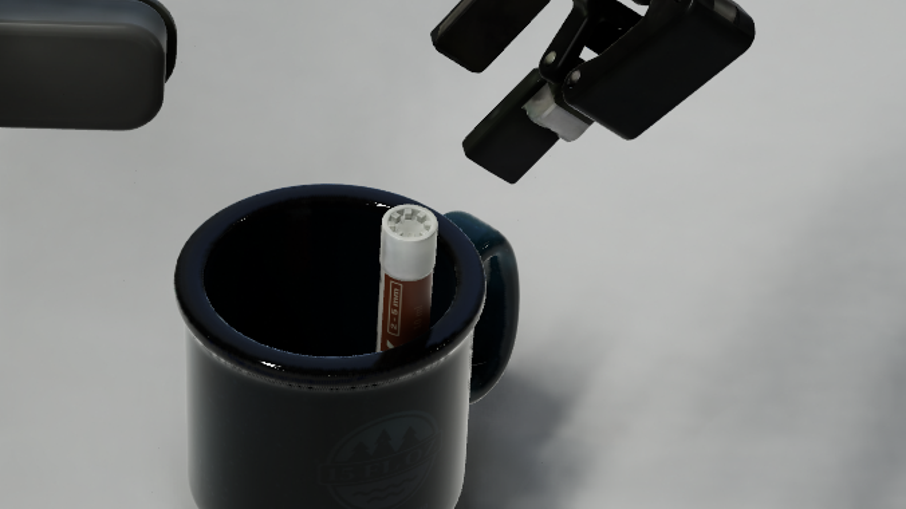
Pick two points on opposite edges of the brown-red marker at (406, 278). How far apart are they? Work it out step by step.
Physical size ≈ 1.7 cm
Edges: (380, 277), (432, 280)
Size in the image = √((432 - 380)² + (280 - 277)²) = 52 px
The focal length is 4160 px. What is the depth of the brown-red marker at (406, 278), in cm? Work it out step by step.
Distance = focal length · physical size / size in the image = 4160 · 1.7 / 52 = 136.0 cm
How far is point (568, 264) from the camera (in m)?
1.551
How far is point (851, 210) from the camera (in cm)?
158.9
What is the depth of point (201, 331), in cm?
135.9
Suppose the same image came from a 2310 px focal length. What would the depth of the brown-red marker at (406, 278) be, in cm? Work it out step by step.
Distance = focal length · physical size / size in the image = 2310 · 1.7 / 52 = 75.5 cm
